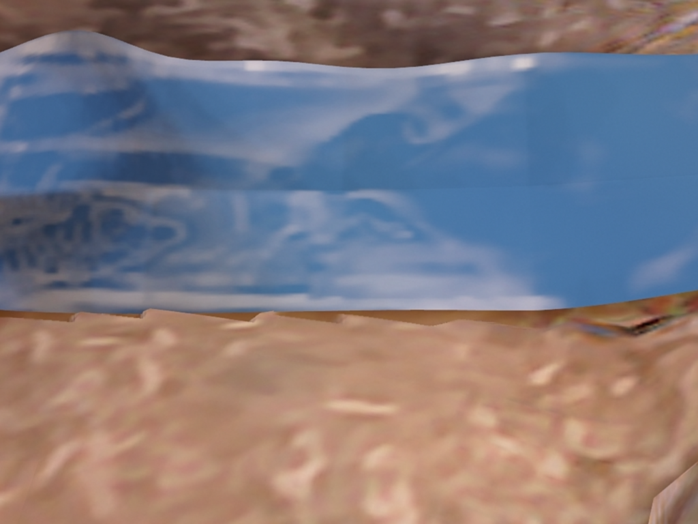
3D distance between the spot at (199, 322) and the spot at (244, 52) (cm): 11.1
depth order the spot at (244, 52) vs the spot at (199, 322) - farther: spot at (244, 52)
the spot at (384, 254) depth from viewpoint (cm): 59.1
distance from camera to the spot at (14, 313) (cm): 58.1
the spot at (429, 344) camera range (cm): 56.4
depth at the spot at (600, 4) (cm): 66.8
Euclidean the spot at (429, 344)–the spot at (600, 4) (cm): 13.7
